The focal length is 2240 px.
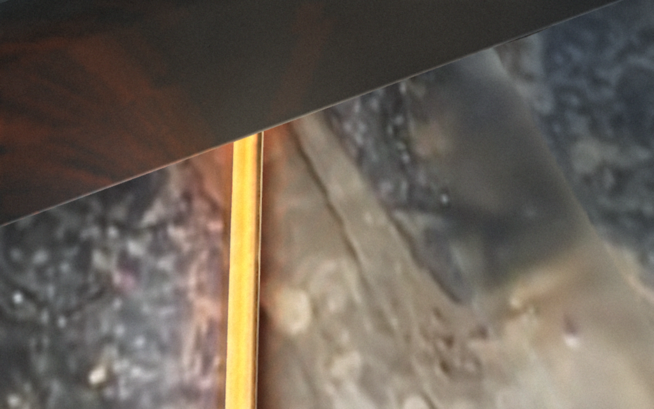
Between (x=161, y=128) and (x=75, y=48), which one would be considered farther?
(x=161, y=128)

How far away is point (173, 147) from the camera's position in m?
0.858

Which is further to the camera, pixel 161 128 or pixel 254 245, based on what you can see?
pixel 254 245

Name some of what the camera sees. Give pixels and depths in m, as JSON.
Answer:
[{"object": "long thin yellow strip", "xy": [244, 225], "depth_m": 0.960}]

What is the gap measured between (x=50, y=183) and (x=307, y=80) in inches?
4.15

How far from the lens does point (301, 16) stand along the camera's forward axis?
2.661 ft

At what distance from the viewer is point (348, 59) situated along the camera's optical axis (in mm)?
857

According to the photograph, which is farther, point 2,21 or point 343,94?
point 343,94

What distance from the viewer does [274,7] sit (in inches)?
31.39

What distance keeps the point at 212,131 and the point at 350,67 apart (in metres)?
0.059

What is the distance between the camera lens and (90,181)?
85.3 cm

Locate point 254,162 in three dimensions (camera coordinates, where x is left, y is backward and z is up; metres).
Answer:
(0.032, -0.974, 0.018)

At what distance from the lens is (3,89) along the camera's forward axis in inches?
30.17

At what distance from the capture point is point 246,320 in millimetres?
940

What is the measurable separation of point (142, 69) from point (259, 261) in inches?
7.25

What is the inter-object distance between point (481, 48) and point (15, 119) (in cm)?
20.6

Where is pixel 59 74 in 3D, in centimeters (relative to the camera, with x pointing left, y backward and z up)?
(9.2, -77.4, 4.5)

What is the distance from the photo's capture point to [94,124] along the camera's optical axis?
32.13 inches
